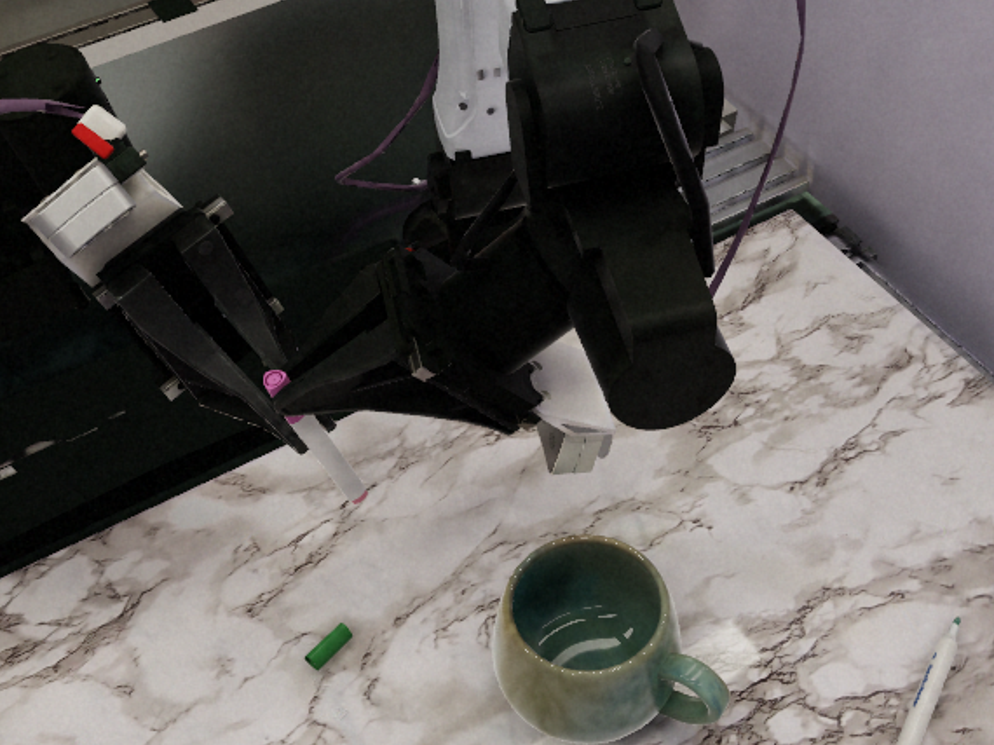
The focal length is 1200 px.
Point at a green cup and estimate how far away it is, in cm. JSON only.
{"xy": [611, 655], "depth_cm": 73.8}
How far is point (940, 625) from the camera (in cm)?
75.4
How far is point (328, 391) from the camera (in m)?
0.596
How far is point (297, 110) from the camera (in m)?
1.107
